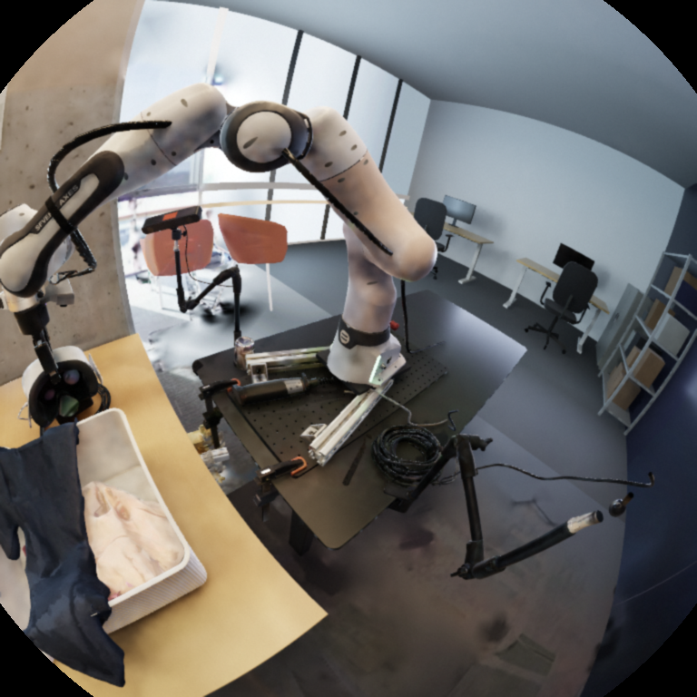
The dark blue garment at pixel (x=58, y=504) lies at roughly 24.6 cm from the camera.
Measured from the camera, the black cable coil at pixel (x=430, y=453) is 61.3 cm away.
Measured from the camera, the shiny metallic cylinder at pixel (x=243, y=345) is 73.2 cm away.
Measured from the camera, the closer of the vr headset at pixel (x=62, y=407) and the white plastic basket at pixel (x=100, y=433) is the white plastic basket.
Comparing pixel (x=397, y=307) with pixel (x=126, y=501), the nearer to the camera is pixel (x=126, y=501).
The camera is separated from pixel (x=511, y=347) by 117.0 cm.
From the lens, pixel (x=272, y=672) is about 58.4 cm away.
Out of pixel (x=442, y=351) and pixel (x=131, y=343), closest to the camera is pixel (x=131, y=343).
